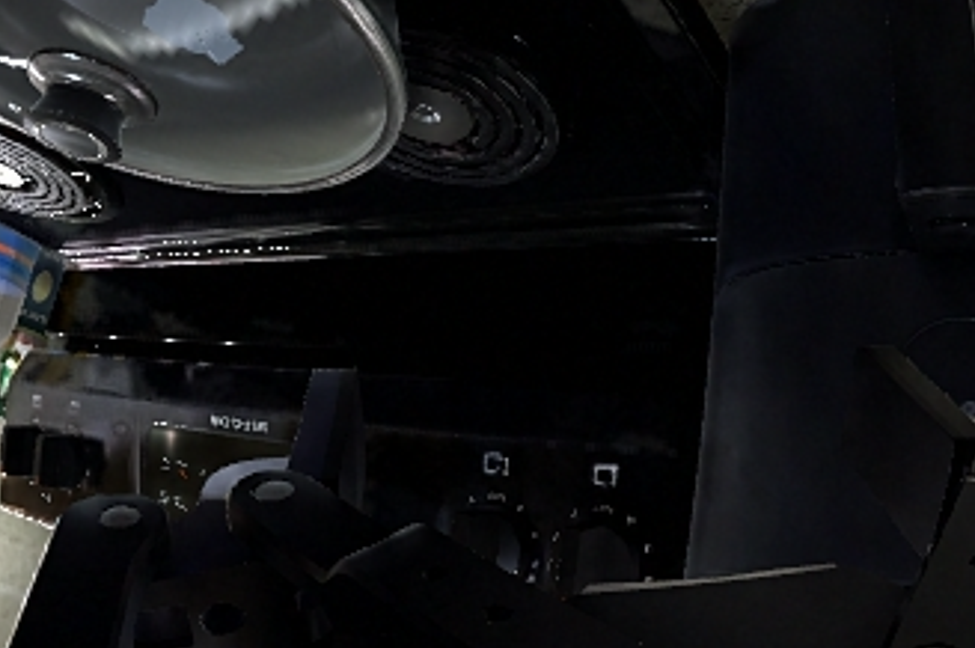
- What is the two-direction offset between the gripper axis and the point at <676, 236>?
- To center the point at <676, 236> on the tool axis, the gripper moves 4.9 in right and 3.4 in down.
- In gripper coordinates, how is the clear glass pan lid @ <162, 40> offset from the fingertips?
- 5.2 in left, 1.9 in up and 7.7 in forward, relative to the hand.
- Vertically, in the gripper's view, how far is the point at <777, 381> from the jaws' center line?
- Moving 3.1 in down aligns it.
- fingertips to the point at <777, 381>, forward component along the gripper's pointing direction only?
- 6.6 in.
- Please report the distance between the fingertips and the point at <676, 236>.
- 16.8 in.
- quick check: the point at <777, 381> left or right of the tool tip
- Right, no doubt.
